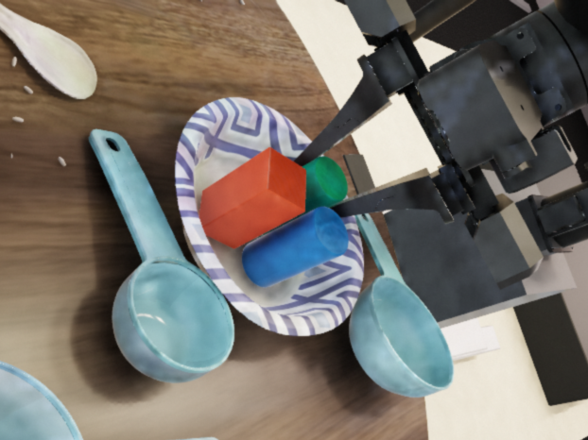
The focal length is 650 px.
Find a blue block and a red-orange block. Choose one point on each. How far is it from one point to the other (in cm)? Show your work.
Blue block: at (269, 269), depth ≈ 37.7 cm
Red-orange block: at (242, 193), depth ≈ 35.2 cm
Gap across the image ≈ 4.6 cm
Depth gap = 37.7 - 35.2 = 2.5 cm
Total distance = √(gap across the image² + depth gap²) = √(4.6² + 2.5²) = 5.2 cm
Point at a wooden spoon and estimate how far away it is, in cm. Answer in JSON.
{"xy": [81, 76], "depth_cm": 36.2}
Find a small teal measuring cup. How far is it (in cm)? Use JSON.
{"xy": [166, 337], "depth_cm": 33.3}
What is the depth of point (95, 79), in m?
0.366
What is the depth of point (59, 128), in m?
0.340
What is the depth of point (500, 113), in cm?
28.0
